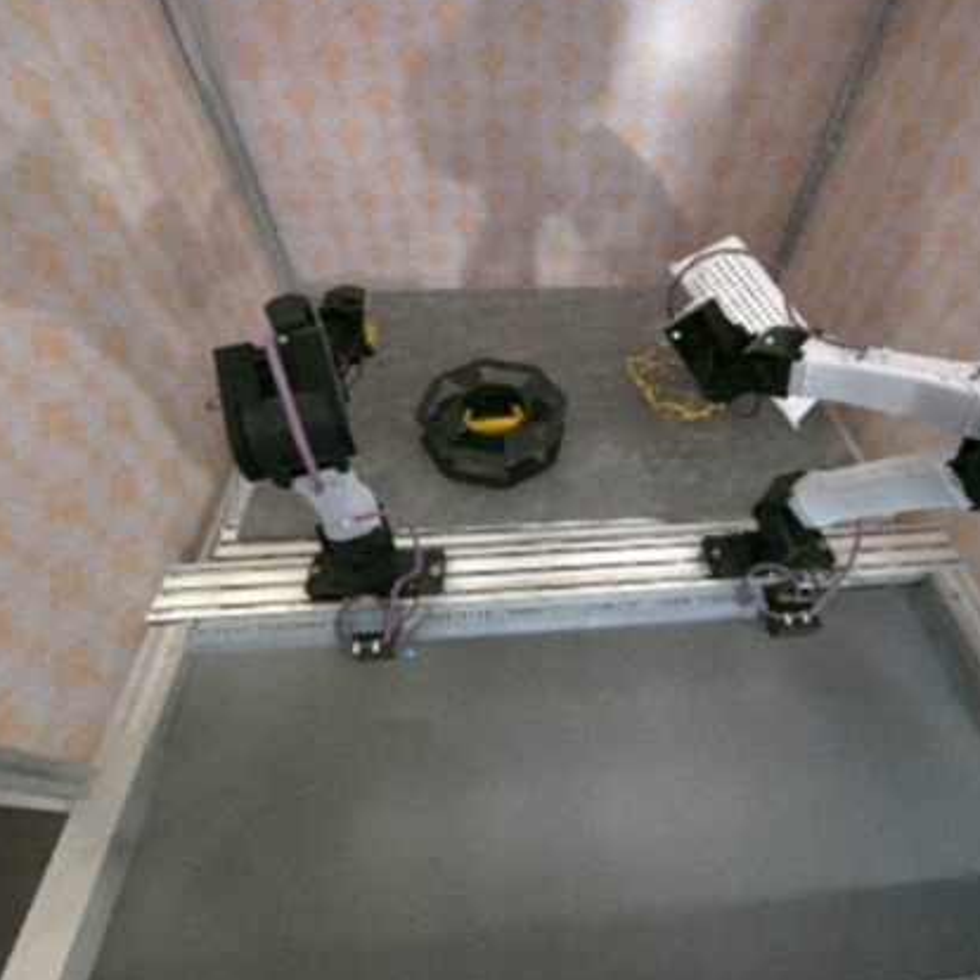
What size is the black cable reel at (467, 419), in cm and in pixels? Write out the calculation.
True size ≈ 26.1 cm
Edges: (416, 411), (562, 435)
Apparent size = √((562 - 416)² + (435 - 411)²) = 148 px
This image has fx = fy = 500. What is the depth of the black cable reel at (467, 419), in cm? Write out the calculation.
Distance from the camera = focal length · true size / apparent size = 500 · 26.1 / 148 = 88.2 cm
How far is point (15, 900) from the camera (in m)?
1.079
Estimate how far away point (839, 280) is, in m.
1.066
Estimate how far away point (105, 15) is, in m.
0.676
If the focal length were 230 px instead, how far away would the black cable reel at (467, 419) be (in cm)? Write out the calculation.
Distance from the camera = focal length · true size / apparent size = 230 · 26.1 / 148 = 40.6 cm
